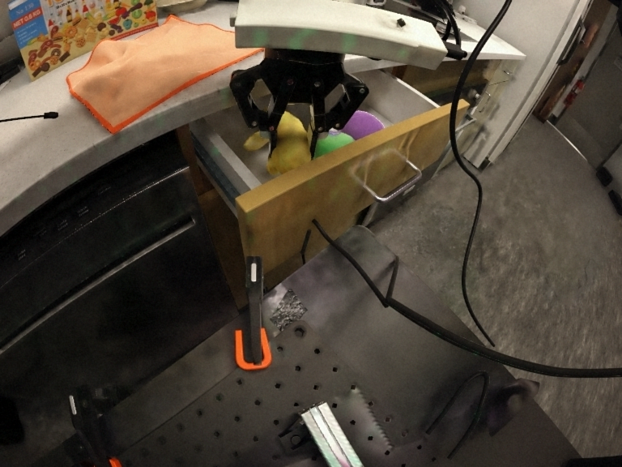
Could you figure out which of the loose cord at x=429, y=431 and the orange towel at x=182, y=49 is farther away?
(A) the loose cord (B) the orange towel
B
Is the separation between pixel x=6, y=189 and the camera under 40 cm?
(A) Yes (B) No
A
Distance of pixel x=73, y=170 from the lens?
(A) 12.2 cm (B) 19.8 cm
B
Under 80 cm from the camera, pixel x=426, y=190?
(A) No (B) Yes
A
